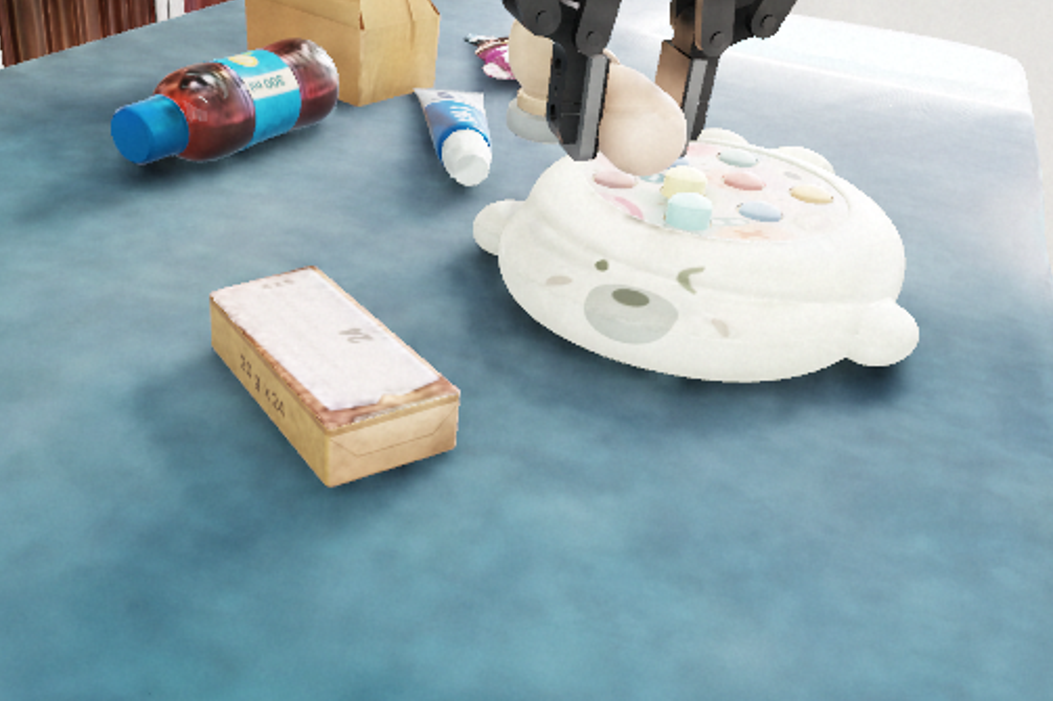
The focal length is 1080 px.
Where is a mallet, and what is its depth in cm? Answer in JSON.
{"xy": [641, 137], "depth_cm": 35.3}
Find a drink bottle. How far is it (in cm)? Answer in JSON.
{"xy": [248, 101], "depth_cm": 63.6}
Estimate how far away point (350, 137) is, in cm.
71.4
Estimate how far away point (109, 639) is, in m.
0.32
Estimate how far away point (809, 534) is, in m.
0.40
